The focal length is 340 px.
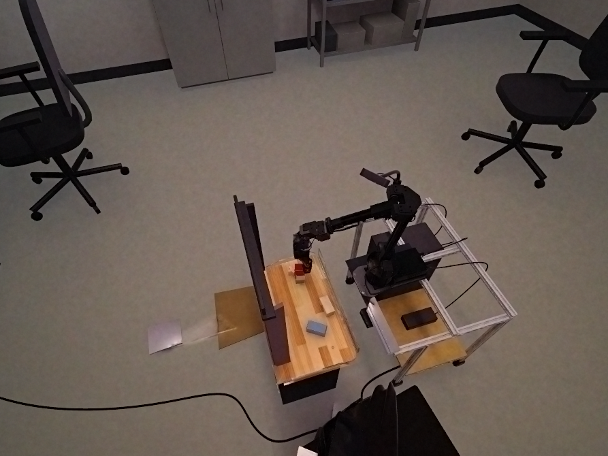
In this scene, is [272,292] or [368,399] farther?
[272,292]

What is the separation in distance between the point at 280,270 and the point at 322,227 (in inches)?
14.37

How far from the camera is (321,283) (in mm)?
1196

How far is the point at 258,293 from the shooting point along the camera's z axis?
73.1 cm

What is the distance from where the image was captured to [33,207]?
6.610 feet

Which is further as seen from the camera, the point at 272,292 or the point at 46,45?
the point at 46,45

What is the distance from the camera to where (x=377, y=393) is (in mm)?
995

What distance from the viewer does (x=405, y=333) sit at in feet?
4.799

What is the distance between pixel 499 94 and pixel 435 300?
64.29 inches

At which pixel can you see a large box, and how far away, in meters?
(421, 437), 0.958 meters

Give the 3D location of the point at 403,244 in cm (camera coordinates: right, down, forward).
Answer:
(36.5, 6.1, 126.5)

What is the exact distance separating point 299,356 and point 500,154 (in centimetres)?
200.6

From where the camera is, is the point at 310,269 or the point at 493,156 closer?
the point at 310,269

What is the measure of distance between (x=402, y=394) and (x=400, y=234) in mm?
481

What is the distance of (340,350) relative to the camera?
1.053m

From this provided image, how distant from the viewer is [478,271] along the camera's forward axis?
1218 millimetres

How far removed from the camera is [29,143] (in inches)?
64.47

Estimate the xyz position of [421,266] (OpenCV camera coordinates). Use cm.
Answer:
(38.8, 12.7, 114.5)
